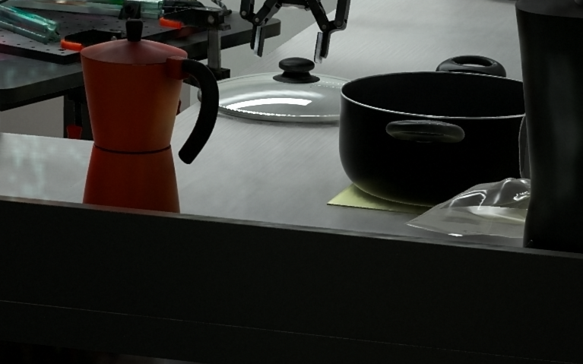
Give me the depth of the red moka pot located at x=141, y=108. Use metres. Answer: 2.66 m
Checking: how far is point x=395, y=174 from my camera right now? Use metres. Answer: 2.99 m
How far is it from the clear plastic bag located at x=495, y=210 over to point x=413, y=184? Use metres. Answer: 0.14 m
Of point x=495, y=324 and point x=17, y=11, is the latter farther from the camera? Answer: yep
Estimate depth: the clear plastic bag located at x=495, y=210. Use metres. Answer: 2.87 m
point x=516, y=295 vs point x=413, y=184, which is further away Answer: point x=413, y=184
